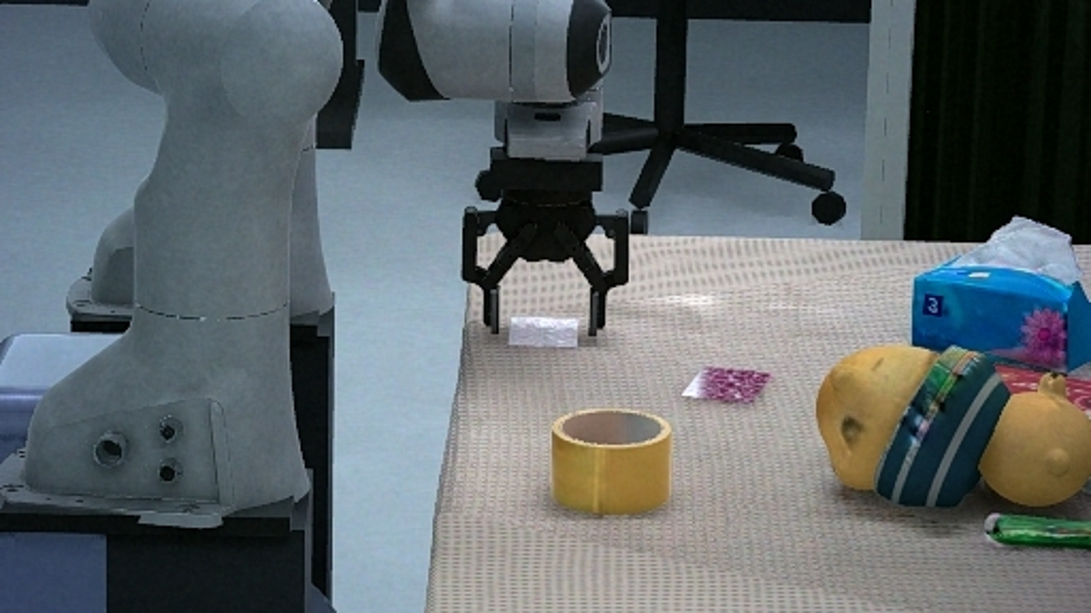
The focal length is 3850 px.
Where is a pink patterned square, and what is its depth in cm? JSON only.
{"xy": [753, 384], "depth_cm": 307.2}
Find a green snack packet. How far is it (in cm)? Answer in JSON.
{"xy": [998, 524], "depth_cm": 272.0}
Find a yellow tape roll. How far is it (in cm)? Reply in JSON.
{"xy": [616, 448], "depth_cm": 274.3}
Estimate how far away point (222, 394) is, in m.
2.694
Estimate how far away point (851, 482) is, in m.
2.798
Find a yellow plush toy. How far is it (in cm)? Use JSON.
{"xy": [949, 413], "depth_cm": 275.3}
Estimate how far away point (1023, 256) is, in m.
3.200
